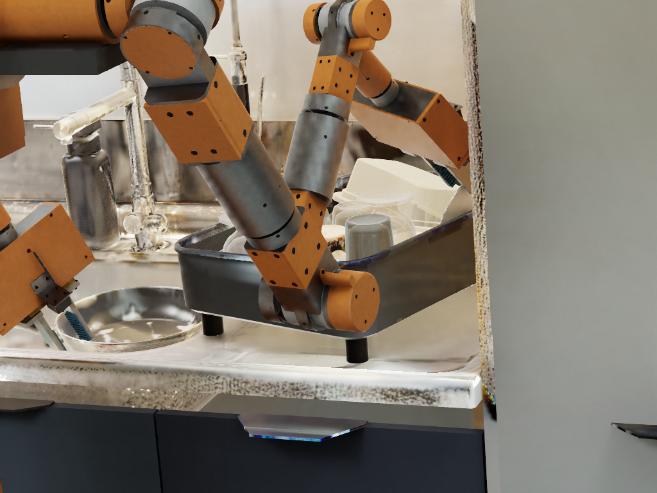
depth of the tap near 145,212

2.77 m.

depth of point 86,347

2.53 m.

depth of point 42,401

2.42 m.

depth of point 278,449

2.32 m.

depth of point 359,479

2.30 m.

depth of point 614,330

2.13 m.

what depth is point 76,216 at

2.79 m.

What is the distance between the camera and point 194,121?

1.86 m.

